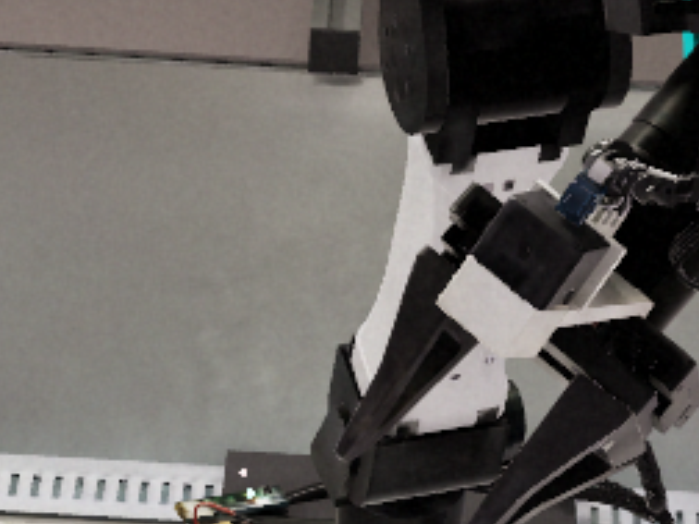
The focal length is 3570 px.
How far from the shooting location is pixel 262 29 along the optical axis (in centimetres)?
218.7

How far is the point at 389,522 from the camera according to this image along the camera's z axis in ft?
5.598

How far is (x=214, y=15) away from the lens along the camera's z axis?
219.7 cm

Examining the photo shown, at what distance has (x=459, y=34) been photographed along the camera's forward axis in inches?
57.11

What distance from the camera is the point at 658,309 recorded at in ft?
4.035

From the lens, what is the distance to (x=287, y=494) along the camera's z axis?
1814mm

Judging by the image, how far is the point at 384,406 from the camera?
1.233m

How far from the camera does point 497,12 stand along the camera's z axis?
4.782ft
